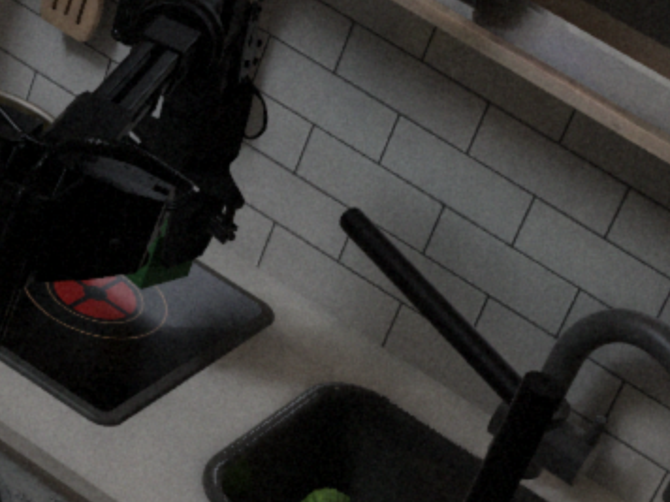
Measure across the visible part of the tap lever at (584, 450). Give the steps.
Real size ≈ 4.6 cm
Edge pixels: (564, 481), (605, 419)
Size in pixels = sqrt((605 - 564)^2 + (481 - 419)^2) = 74 px
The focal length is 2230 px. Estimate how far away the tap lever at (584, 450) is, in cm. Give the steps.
Distance = focal length * real size / size in pixels = 2230 * 4.6 / 74 = 138.6 cm
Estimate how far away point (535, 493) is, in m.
1.331
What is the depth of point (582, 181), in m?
1.302
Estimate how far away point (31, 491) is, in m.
1.256
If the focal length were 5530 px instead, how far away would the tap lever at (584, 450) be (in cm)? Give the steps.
Distance = focal length * real size / size in pixels = 5530 * 4.6 / 74 = 343.8 cm
